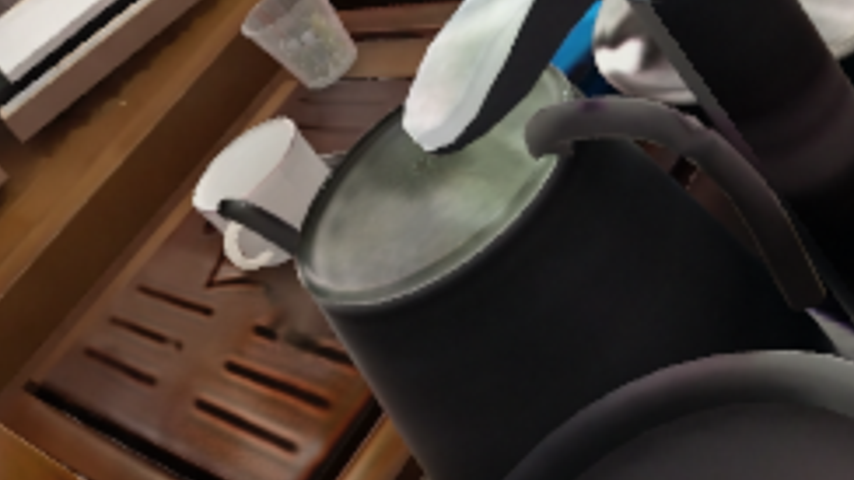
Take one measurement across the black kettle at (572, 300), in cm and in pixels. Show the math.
True size ≈ 14.0 cm
Edge pixels: (389, 415), (762, 182)
Size in the image = √((762 − 389)² + (415 − 182)²) = 440 px
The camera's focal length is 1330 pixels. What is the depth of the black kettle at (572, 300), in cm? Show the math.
Distance = focal length × true size ÷ size in the image = 1330 × 14.0 ÷ 440 = 42.3 cm
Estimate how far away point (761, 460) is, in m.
0.174
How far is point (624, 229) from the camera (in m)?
0.409
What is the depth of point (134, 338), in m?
0.841
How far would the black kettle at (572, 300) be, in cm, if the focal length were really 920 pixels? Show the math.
Distance = focal length × true size ÷ size in the image = 920 × 14.0 ÷ 440 = 29.3 cm
